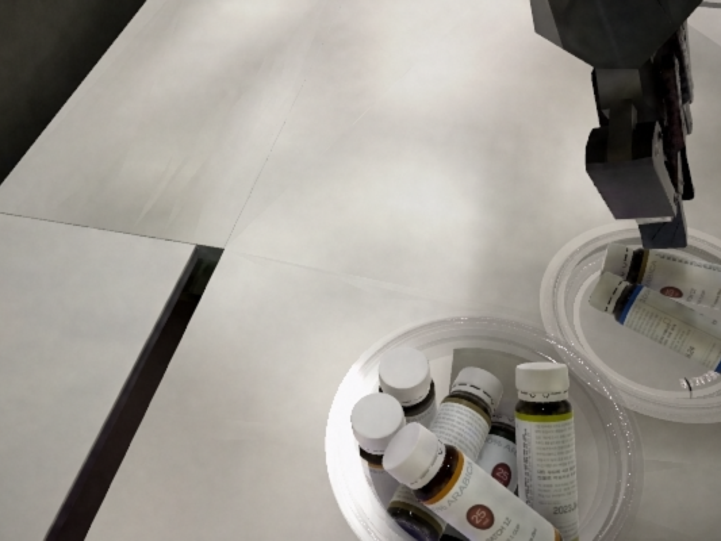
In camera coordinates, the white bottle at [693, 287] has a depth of 396 mm.
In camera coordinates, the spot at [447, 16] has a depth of 613 mm.
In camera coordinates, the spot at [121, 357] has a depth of 410 mm.
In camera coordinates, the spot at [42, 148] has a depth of 530 mm.
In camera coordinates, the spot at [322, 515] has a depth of 347 mm.
